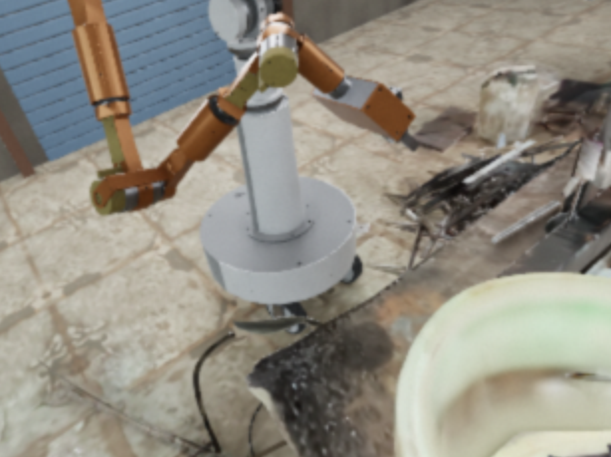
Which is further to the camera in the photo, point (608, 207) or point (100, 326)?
point (100, 326)

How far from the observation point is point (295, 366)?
0.60 meters

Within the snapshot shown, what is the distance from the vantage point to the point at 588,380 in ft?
1.83

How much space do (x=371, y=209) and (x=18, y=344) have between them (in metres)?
1.62

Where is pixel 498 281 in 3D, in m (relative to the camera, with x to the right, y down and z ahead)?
(0.210, 0.061, 0.528)

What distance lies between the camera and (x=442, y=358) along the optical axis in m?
0.50

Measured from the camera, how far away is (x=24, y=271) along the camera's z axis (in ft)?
6.30

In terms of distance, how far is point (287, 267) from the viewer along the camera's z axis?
1325 mm

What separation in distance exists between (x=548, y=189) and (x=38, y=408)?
1592 mm

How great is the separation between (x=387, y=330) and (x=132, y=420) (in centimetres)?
104.8

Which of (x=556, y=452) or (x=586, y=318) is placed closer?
(x=556, y=452)

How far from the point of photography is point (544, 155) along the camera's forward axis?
2284mm

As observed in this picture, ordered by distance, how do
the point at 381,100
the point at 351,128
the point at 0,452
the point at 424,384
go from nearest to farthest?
the point at 424,384 < the point at 381,100 < the point at 0,452 < the point at 351,128

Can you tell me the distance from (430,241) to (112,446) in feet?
4.58

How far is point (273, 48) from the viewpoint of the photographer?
1.752 ft

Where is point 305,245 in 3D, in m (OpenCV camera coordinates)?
(-0.011, 0.056, 1.397)

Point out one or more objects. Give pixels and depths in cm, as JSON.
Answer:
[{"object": "green plastic basin", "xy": [510, 364], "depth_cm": 55.2}]

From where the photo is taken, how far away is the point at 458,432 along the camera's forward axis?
524 mm
